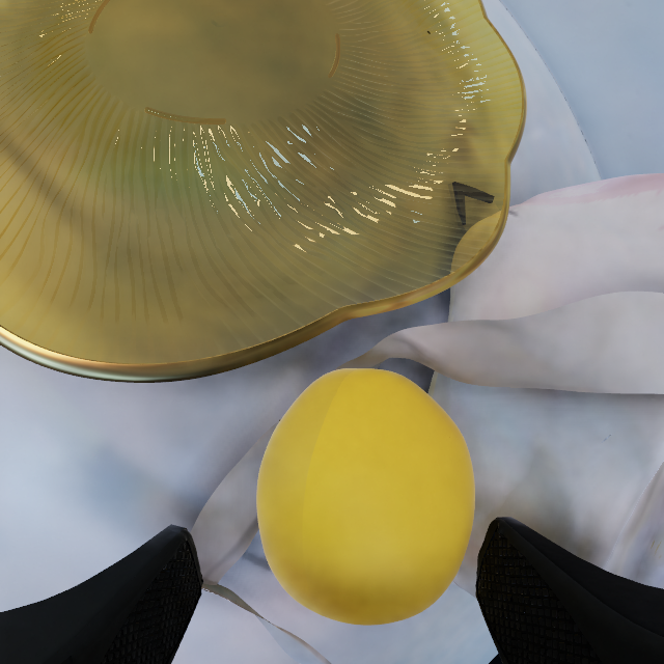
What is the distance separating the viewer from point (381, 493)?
6.1 cm

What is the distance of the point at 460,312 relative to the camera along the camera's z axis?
0.406 ft

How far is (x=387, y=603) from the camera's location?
0.198 ft

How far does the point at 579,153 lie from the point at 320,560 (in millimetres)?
350

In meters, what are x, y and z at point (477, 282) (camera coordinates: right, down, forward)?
(0.056, -0.019, 0.118)

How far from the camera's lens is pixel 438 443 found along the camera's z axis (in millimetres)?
69

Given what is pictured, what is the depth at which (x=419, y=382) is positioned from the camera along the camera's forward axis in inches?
5.44

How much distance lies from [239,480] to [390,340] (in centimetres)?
6.3

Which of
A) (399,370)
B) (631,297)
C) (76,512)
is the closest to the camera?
(631,297)

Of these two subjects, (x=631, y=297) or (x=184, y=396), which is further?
(x=184, y=396)

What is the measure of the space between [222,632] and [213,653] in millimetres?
21

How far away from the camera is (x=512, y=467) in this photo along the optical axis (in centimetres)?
8.6

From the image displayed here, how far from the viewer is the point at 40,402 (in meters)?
0.074

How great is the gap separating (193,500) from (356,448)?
72mm

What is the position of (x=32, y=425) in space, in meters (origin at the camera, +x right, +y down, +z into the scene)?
(-0.095, 0.030, 0.073)

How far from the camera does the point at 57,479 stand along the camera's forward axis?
77 millimetres
